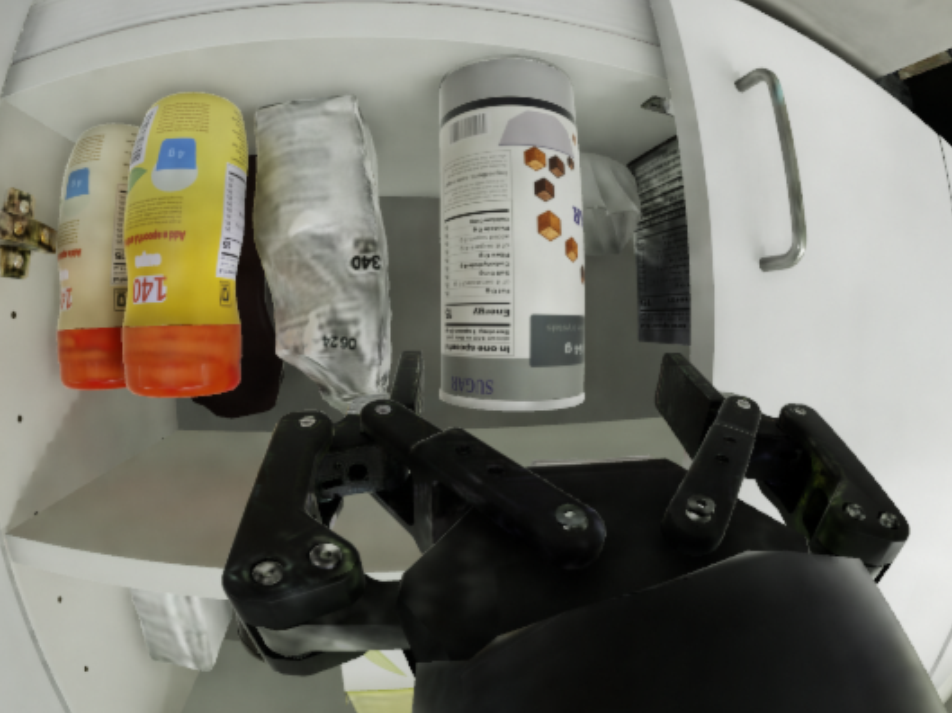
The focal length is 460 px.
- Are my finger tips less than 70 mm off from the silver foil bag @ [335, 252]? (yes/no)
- no
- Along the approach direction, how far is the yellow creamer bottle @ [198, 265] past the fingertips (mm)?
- 59 mm
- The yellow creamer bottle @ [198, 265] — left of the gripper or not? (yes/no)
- yes
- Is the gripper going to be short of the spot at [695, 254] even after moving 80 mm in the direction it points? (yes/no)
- no
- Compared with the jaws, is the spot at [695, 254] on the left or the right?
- right
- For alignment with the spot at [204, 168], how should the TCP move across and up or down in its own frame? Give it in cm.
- 16.7 cm to the left, then 7.4 cm up
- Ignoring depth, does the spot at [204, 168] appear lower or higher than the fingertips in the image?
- higher
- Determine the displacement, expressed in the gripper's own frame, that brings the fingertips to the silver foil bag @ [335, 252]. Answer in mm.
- 98 mm to the left, then 21 mm up, then 89 mm forward
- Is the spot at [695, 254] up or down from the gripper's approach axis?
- up
